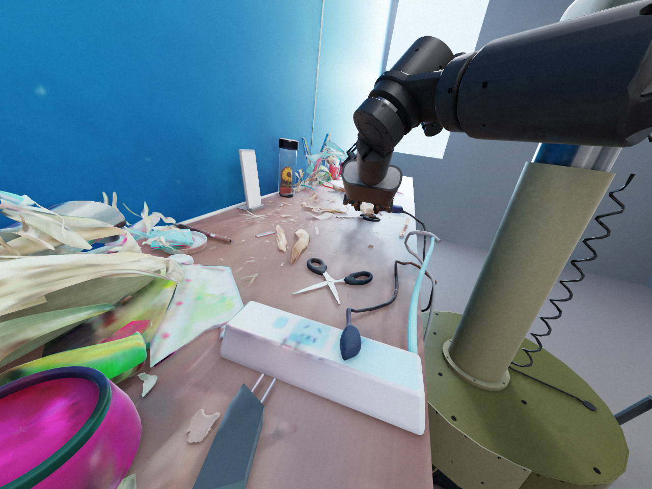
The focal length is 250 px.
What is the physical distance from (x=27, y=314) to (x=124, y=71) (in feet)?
1.243

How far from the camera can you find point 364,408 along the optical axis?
21.3 centimetres

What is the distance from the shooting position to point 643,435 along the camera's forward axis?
105.5 cm

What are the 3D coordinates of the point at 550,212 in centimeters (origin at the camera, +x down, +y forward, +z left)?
(-6.9, 55.2, -48.9)

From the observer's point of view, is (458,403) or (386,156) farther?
(458,403)

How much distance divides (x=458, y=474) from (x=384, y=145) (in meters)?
0.804

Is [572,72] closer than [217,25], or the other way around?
[572,72]

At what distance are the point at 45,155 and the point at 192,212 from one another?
26.3 centimetres

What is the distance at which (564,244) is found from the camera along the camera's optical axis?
56.4 cm

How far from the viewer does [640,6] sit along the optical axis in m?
0.114

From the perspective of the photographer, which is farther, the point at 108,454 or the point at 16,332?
the point at 16,332

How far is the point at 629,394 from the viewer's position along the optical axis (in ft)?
4.105

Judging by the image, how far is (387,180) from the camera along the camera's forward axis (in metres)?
0.409

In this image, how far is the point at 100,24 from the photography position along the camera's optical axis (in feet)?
1.146

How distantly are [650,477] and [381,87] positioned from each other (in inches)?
63.70

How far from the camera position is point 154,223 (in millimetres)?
432

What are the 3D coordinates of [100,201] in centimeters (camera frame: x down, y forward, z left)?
(-6.4, 37.9, 33.7)
